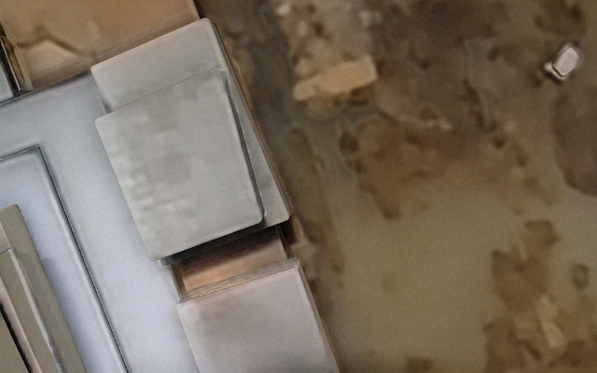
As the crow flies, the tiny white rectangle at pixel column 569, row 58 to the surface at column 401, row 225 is 95 mm.
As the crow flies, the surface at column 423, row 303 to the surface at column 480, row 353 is 34 mm.
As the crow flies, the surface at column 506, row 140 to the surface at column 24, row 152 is 192 mm.
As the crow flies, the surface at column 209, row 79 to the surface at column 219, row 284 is 84 mm.
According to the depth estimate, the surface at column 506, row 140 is 286 mm from the camera.
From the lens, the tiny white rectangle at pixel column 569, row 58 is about 277 mm away.
